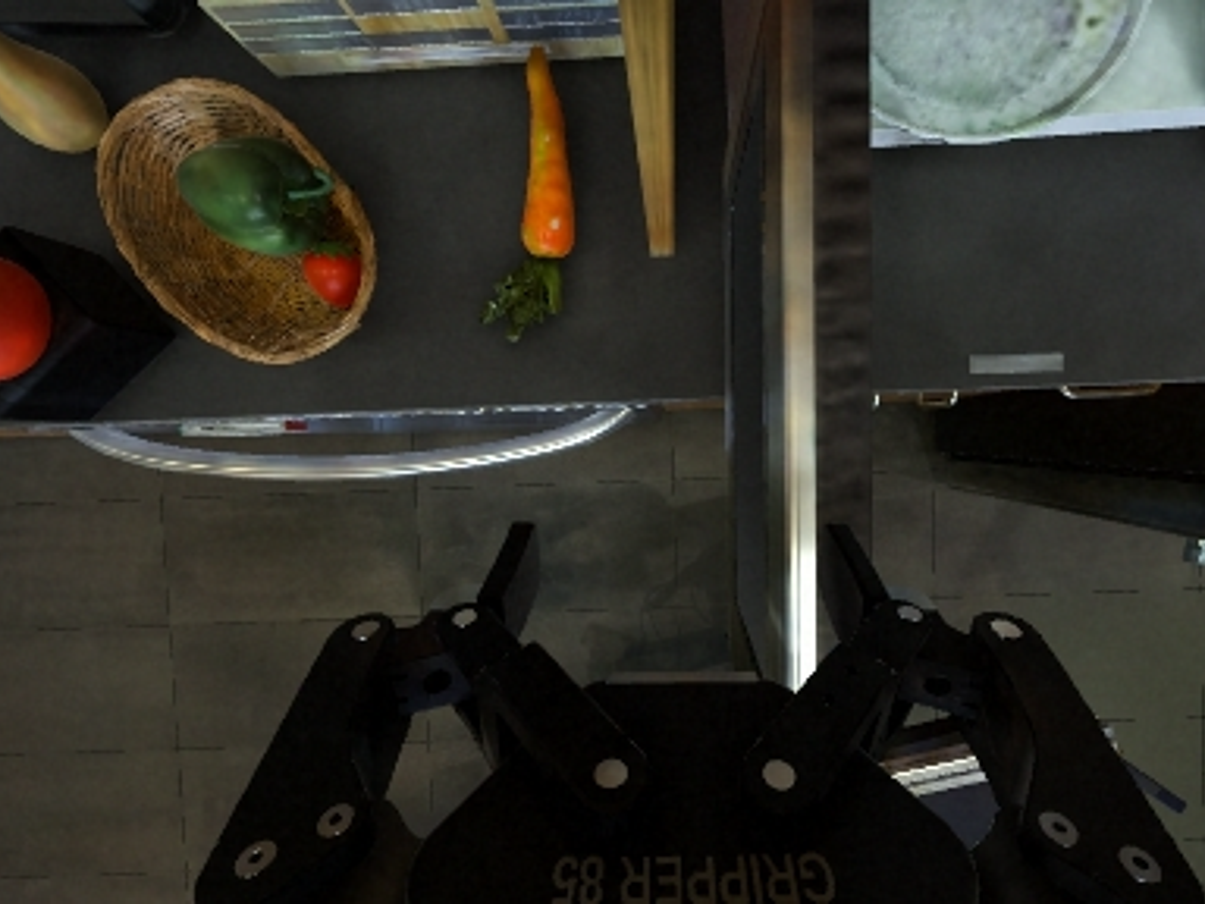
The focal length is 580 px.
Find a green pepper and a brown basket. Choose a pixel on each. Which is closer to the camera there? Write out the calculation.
Green pepper: pixel (249, 193), depth ≈ 39.6 cm
Brown basket: pixel (218, 255), depth ≈ 47.6 cm
Compare the depths: 39.6 < 47.6
Answer: green pepper
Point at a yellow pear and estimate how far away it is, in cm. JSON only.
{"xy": [45, 95], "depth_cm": 42.4}
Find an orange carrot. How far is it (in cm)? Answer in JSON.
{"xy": [550, 211], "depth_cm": 44.0}
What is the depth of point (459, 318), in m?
0.48
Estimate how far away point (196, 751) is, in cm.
137.3
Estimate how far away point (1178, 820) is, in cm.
135.3
